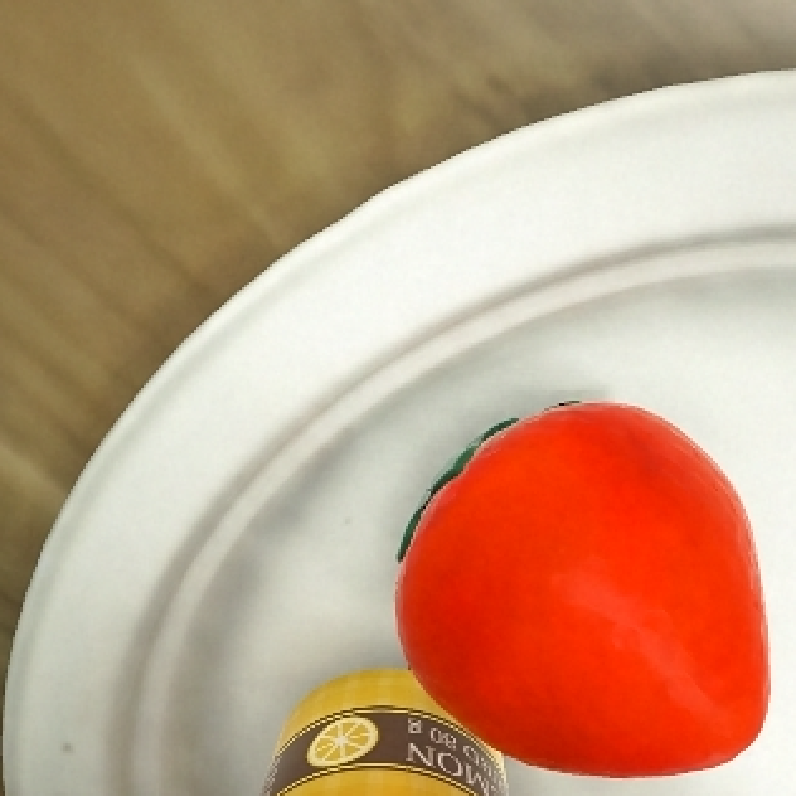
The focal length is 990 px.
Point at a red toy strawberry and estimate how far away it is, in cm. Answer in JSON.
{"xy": [613, 532], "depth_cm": 10.4}
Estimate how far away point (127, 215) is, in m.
0.127
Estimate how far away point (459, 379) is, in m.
0.134
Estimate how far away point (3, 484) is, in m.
0.144
